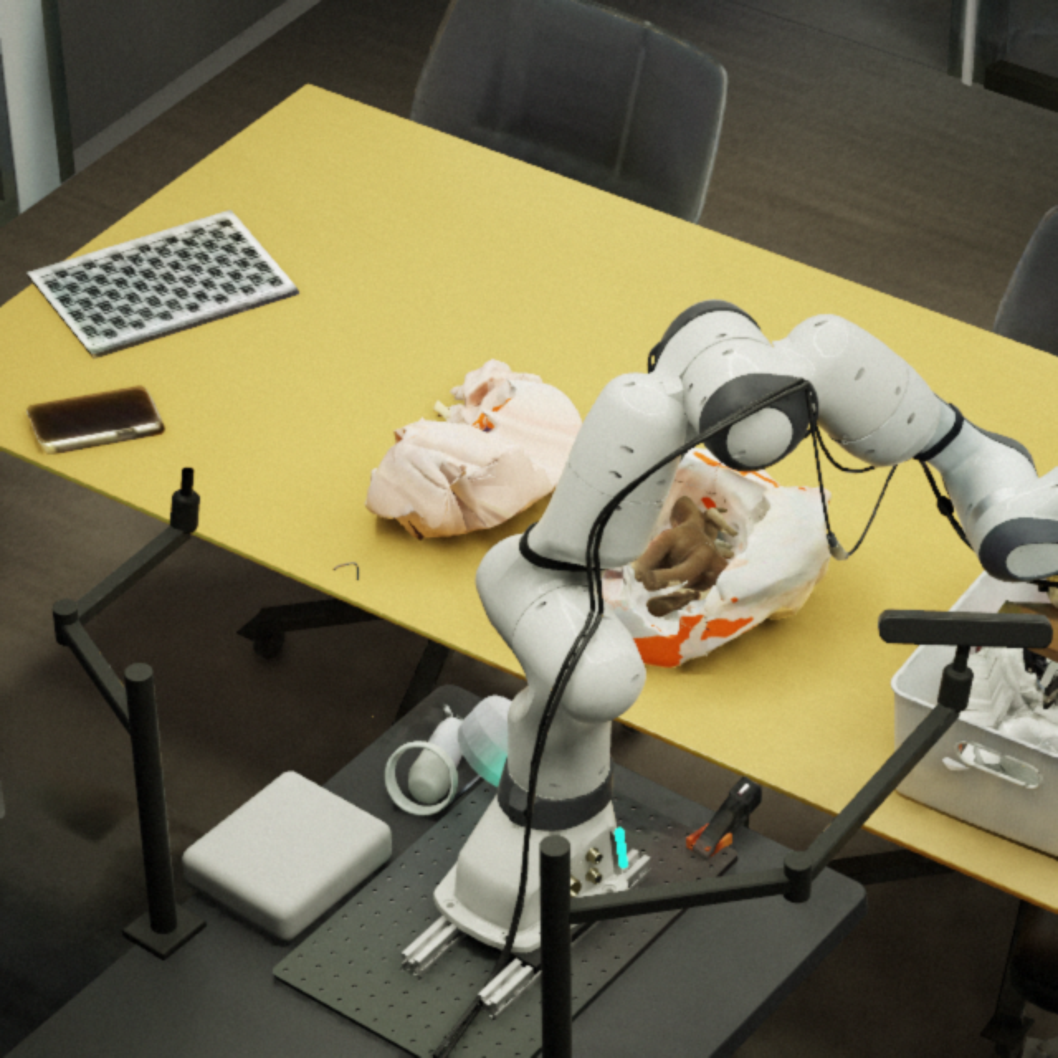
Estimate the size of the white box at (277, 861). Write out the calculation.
Physical span ≈ 18.5 cm
Edges: (223, 907), (349, 803)
Apparent span = sqrt((349 - 223)^2 + (907 - 803)^2) = 163 px
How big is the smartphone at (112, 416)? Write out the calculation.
Physical span ≈ 15.8 cm
Edges: (34, 431), (156, 408)
Apparent span = sqrt((156 - 34)^2 + (431 - 408)^2) = 124 px
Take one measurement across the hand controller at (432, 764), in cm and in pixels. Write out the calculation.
Physical span ≈ 7.3 cm
Edges: (410, 742), (456, 788)
Apparent span = sqrt((456 - 410)^2 + (788 - 742)^2) = 65 px
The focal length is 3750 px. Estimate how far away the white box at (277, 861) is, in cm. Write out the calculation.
Distance from the camera = focal length * physical span / apparent span = 3750 * 18.5 / 163 = 425.6 cm
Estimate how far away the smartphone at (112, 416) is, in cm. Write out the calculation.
Distance from the camera = focal length * physical span / apparent span = 3750 * 15.8 / 124 = 477.8 cm
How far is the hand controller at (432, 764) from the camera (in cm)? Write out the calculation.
Distance from the camera = focal length * physical span / apparent span = 3750 * 7.3 / 65 = 421.2 cm
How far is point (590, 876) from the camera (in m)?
4.07
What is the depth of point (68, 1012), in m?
4.03
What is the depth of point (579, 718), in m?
3.86
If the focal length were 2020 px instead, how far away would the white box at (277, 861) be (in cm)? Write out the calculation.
Distance from the camera = focal length * physical span / apparent span = 2020 * 18.5 / 163 = 229.3 cm
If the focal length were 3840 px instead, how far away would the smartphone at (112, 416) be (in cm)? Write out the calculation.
Distance from the camera = focal length * physical span / apparent span = 3840 * 15.8 / 124 = 489.3 cm
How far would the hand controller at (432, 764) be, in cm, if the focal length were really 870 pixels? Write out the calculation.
Distance from the camera = focal length * physical span / apparent span = 870 * 7.3 / 65 = 97.7 cm
